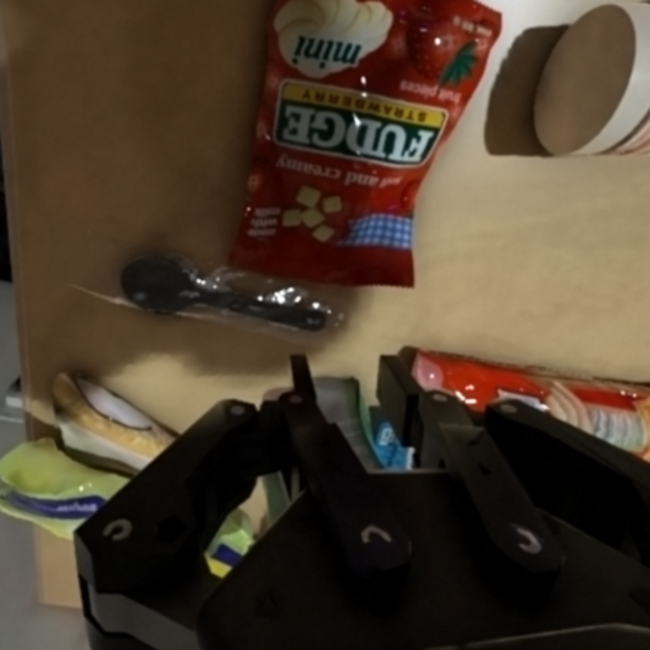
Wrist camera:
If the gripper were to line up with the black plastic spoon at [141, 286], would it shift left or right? left
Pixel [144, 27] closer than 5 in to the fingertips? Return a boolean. False
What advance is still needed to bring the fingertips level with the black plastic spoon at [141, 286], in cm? 7
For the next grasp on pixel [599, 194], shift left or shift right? right
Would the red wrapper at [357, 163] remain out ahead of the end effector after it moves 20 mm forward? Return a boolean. True
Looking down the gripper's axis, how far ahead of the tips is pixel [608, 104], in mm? 7
